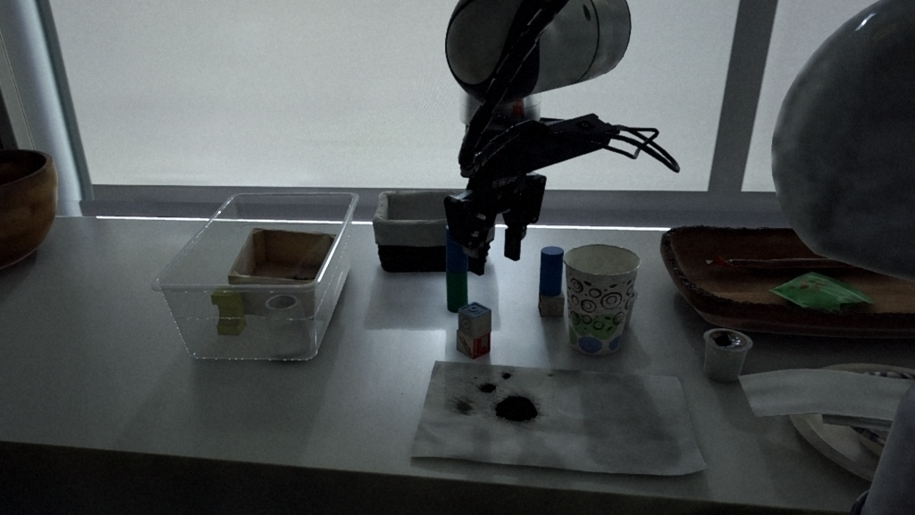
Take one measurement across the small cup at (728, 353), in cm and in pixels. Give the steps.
Actual size ≈ 6.0 cm
Endpoints: (728, 329), (728, 381)
Apparent size = 381 - 329 = 52 px
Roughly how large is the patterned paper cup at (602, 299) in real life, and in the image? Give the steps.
Actual size ≈ 13.4 cm
Endpoints: (602, 244), (602, 354)
Apparent size = 354 - 244 = 110 px
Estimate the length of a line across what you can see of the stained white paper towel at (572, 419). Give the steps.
Actual size ≈ 27.4 cm
Endpoints: (422, 410), (691, 427)
Apparent size = sqrt((691 - 422)^2 + (427 - 410)^2) = 270 px
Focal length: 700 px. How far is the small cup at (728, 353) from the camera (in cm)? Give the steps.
Distance = focal length * actual size / apparent size = 700 * 6.0 / 52 = 80.8 cm
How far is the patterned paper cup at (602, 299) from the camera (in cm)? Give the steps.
Distance = focal length * actual size / apparent size = 700 * 13.4 / 110 = 85.3 cm
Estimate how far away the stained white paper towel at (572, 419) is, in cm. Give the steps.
Distance = focal length * actual size / apparent size = 700 * 27.4 / 270 = 71.0 cm
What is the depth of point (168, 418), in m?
0.769
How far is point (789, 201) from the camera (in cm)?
27.2
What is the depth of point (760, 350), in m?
0.833
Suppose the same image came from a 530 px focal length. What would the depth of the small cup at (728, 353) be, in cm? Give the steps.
Distance = focal length * actual size / apparent size = 530 * 6.0 / 52 = 61.2 cm
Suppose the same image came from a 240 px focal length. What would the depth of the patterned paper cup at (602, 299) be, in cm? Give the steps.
Distance = focal length * actual size / apparent size = 240 * 13.4 / 110 = 29.2 cm
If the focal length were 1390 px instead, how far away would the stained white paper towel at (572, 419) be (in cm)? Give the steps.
Distance = focal length * actual size / apparent size = 1390 * 27.4 / 270 = 141.1 cm
